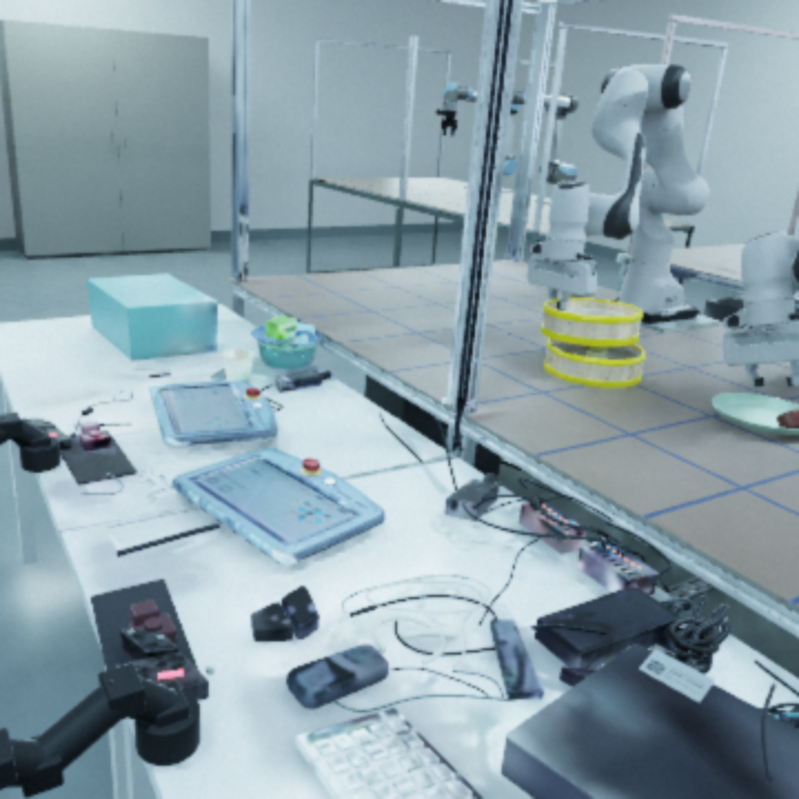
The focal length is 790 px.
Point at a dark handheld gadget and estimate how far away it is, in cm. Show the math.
Position in the image: (345, 671)
Opposite edges: (291, 694), (383, 656)
Apparent size = √((383 − 291)² + (694 − 656)²) = 100 px
True size ≈ 12.3 cm
Distance = focal length × true size ÷ apparent size = 790 × 12.3 ÷ 100 = 97.2 cm
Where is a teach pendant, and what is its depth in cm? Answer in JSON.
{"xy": [249, 491], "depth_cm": 132.3}
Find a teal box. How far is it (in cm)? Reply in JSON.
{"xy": [140, 302], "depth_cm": 197.3}
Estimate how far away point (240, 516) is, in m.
1.240
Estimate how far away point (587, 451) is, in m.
1.431
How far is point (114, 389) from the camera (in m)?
1.823
